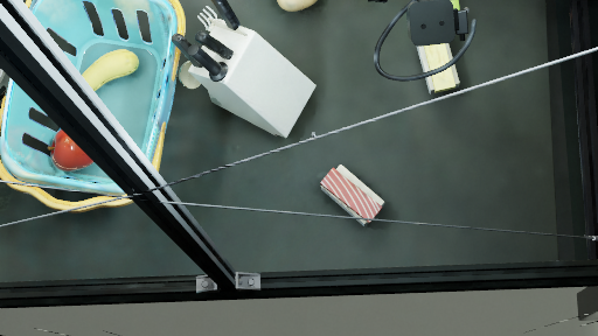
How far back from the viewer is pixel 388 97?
1551mm

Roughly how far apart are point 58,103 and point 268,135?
895 millimetres

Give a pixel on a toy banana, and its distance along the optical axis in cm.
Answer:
[115, 68], 154.1 cm

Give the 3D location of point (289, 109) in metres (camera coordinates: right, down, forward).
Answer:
(-0.012, -0.071, 1.512)

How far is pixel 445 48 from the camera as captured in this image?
152.5 cm

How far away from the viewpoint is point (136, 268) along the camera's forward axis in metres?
1.52

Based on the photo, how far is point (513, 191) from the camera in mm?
1519

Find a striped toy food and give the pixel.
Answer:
[363,201]

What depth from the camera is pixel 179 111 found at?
156.0 cm

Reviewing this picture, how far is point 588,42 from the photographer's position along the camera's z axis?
1.53 meters

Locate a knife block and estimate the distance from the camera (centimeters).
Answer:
(275,109), 149.4 centimeters

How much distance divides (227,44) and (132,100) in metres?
0.18

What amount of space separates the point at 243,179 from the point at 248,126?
0.217 feet

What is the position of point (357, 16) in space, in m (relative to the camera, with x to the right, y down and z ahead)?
(0.074, -0.189, 1.573)

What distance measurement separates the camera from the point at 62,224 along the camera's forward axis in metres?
1.54

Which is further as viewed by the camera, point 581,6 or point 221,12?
point 581,6

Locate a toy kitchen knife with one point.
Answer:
[216,44]

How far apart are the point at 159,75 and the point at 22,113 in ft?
0.60

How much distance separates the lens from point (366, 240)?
4.974ft

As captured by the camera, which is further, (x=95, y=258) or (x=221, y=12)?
(x=95, y=258)
